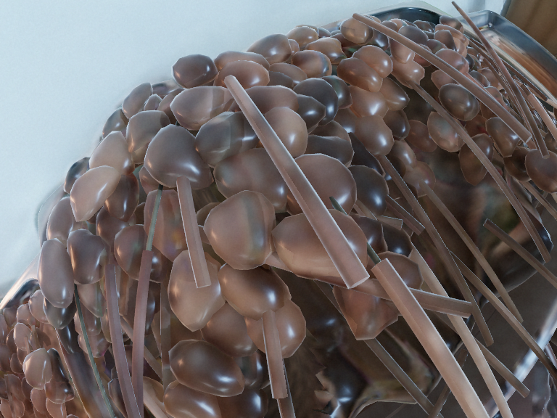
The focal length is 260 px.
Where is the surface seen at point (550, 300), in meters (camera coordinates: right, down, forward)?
(0.176, 0.059, 0.098)

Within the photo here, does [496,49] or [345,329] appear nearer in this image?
[345,329]

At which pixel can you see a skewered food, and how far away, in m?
[51, 271], 0.086 m

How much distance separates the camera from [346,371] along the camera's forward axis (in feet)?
0.414

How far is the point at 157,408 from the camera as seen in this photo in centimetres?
8.3

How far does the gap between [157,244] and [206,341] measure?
4.5 cm

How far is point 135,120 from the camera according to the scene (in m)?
0.117

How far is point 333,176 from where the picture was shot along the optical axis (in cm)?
8.3

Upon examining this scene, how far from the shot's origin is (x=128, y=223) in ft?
0.381

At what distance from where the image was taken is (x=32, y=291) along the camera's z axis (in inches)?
7.75

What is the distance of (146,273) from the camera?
0.277 feet

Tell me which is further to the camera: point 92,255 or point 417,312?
point 92,255

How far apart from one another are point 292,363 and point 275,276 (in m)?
0.124

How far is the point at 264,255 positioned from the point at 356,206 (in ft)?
0.179

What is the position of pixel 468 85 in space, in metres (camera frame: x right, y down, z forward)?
(0.071, -0.046, 0.073)

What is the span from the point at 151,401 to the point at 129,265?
62mm

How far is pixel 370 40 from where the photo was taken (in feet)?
0.465
